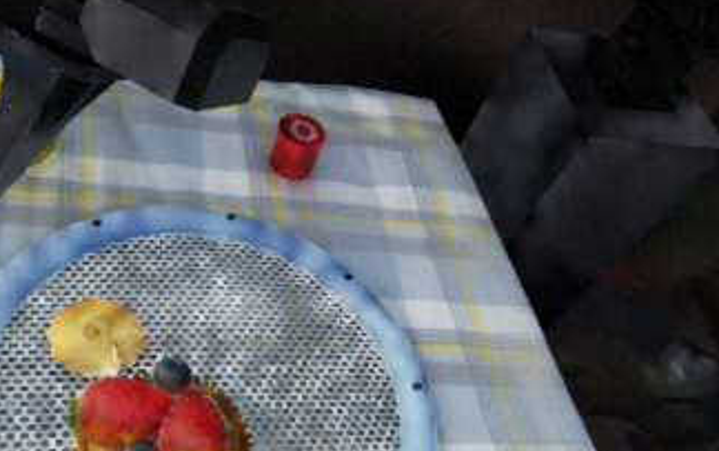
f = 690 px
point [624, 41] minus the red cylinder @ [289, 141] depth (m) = 0.19
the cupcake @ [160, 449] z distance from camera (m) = 0.22
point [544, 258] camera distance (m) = 0.71
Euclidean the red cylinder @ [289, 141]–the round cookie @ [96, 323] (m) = 0.16
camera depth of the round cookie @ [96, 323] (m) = 0.31
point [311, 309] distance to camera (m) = 0.38
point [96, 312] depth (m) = 0.31
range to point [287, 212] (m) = 0.42
